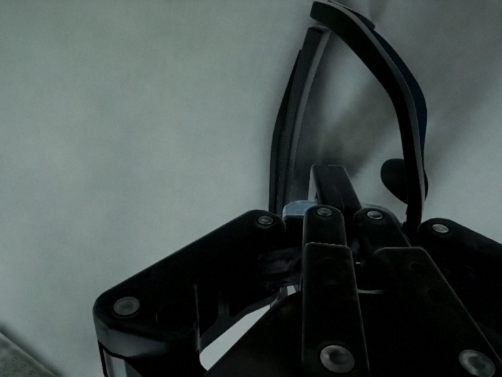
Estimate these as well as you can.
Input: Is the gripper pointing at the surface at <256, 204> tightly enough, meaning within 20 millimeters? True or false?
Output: False
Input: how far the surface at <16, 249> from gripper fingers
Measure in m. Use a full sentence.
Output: The gap from the gripper tips to the surface at <16, 249> is around 0.147 meters.
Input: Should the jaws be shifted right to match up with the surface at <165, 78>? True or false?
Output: False
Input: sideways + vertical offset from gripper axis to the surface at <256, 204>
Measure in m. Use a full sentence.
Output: In the end effector's frame, pointing the fingers straight at the surface at <256, 204> calls for a shift of 0.028 meters to the left and 0.012 meters down.
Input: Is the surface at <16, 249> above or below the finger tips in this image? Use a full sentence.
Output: The surface at <16, 249> appears below the finger tips in the image.
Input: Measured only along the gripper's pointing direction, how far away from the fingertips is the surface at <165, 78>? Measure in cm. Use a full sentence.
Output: The approach depth from the fingertips to the surface at <165, 78> is about 0.6 centimeters.
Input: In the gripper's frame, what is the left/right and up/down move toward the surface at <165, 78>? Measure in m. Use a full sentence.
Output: In the gripper's own frame, pointing the fingers straight at the surface at <165, 78> calls for a shift of 0.063 meters to the left and 0.042 meters up.
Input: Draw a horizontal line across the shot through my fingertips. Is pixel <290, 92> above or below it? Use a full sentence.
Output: Pixel <290, 92> appears above the fingertips in the shot.
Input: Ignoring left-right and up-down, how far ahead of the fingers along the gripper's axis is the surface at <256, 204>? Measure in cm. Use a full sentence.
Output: The forward distance from the fingertips along the approach axis to the surface at <256, 204> is 0.5 centimeters.
